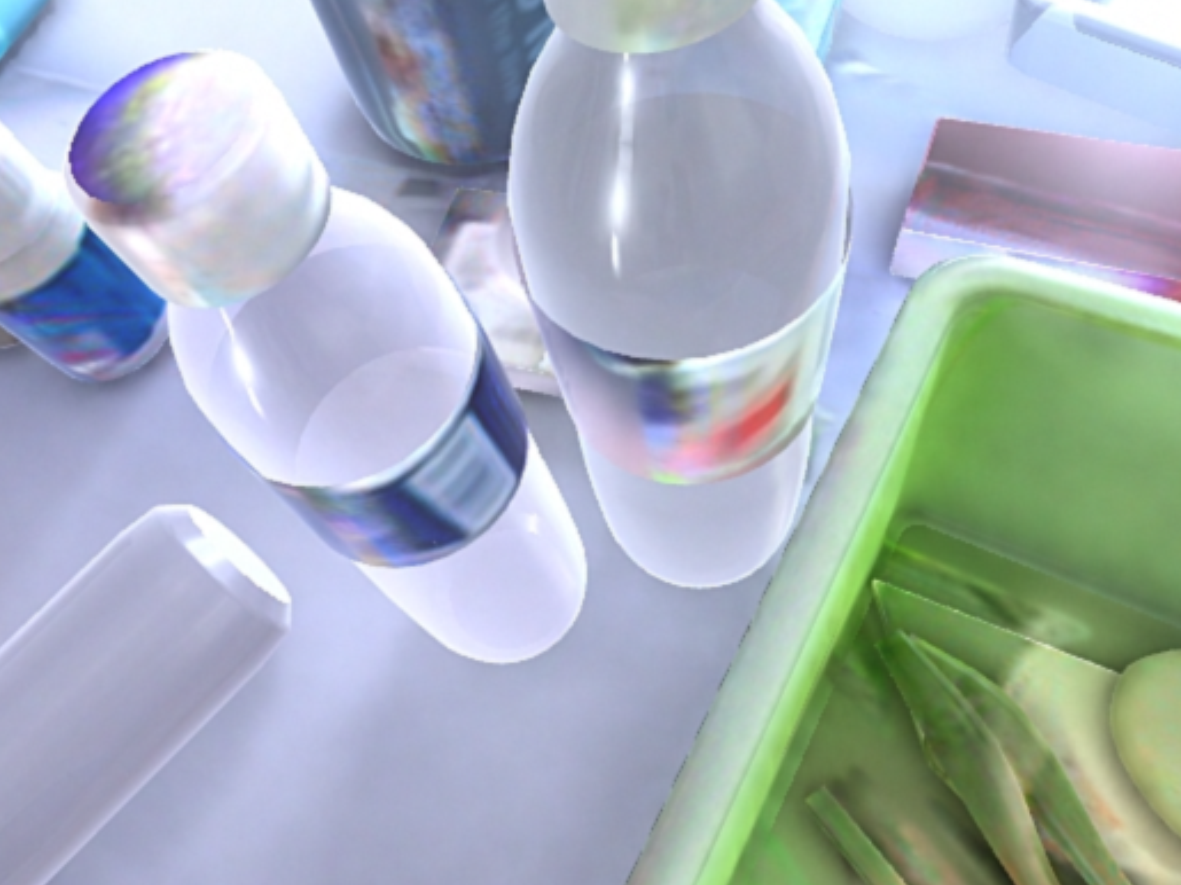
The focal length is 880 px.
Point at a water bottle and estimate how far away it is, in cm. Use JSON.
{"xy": [354, 292], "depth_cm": 14.1}
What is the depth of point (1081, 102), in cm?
34.8
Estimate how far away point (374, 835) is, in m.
0.284
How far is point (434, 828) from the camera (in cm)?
28.1
